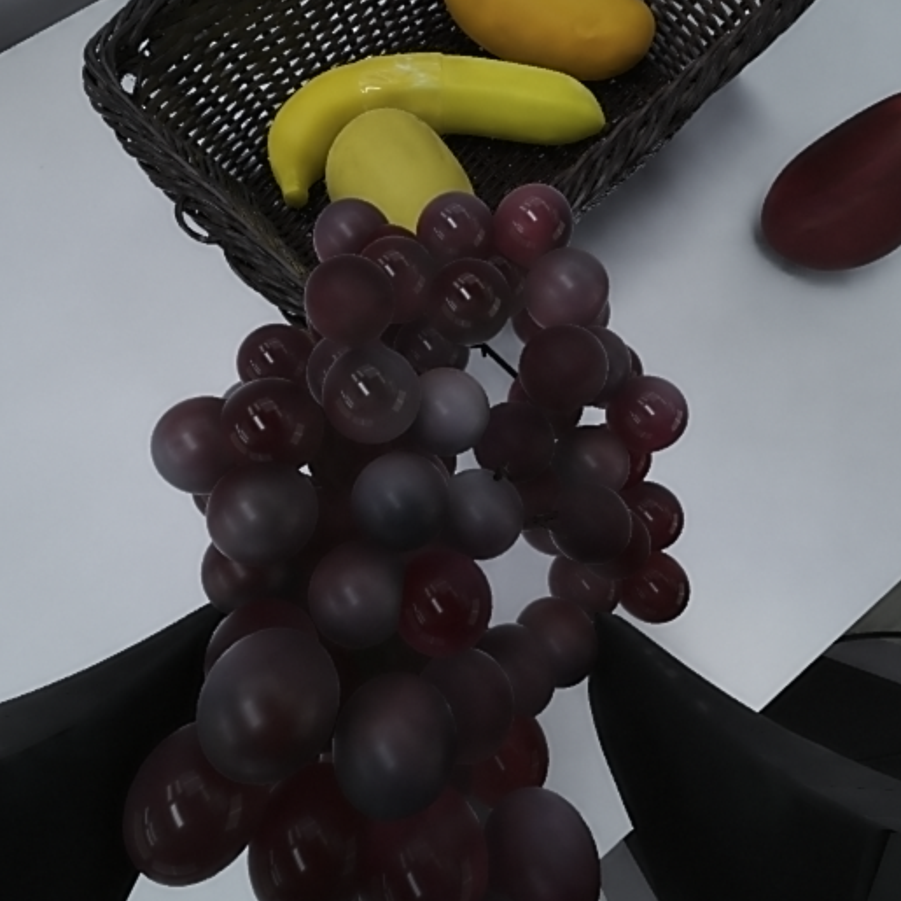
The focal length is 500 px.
Operator: Identify whether the yellow banana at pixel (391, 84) is left or right of the gripper in the image.
a: right
b: left
Robot: b
Operator: From the camera, how far is the orange yellow mango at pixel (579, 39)?
a: 0.26 meters
b: 0.07 meters
c: 0.14 meters
Robot: a
Operator: Before grasping, in my camera's picture, do I need to go up or down to point straight at the orange yellow mango?
a: down
b: up
Robot: b
Operator: How far up or down in the gripper frame must the TCP shift to be aligned with the yellow banana?
a: 0.19 meters down
b: 0.19 meters up
Robot: b
Operator: The yellow banana — how far ahead of the fingertips along the approach axis?
a: 0.17 meters
b: 0.12 meters
Robot: a
Operator: What lateral offset do the fingertips have to make up to be aligned with the orange yellow mango?
a: 0.08 meters right
b: 0.08 meters left
Robot: a
